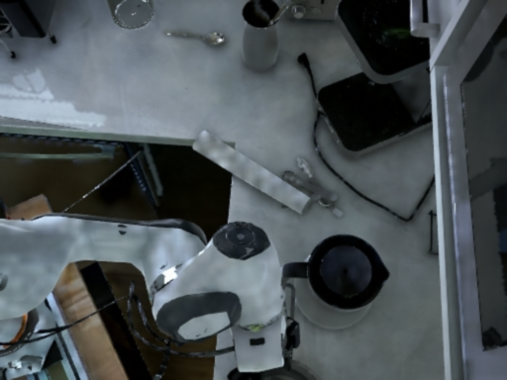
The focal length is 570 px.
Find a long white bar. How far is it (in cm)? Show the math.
Location: (283, 193)
Endpoints: (196, 138), (306, 208)
Apparent span = sqrt((306 - 196)^2 + (208 - 138)^2) = 130 px
Real span: about 28.7 cm
Distance = focal length * real span / apparent span = 570 * 28.7 / 130 = 125.8 cm
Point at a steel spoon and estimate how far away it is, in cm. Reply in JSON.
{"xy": [211, 38], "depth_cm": 136.3}
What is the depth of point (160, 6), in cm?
140.0
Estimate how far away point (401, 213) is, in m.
1.207
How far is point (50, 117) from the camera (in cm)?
128.2
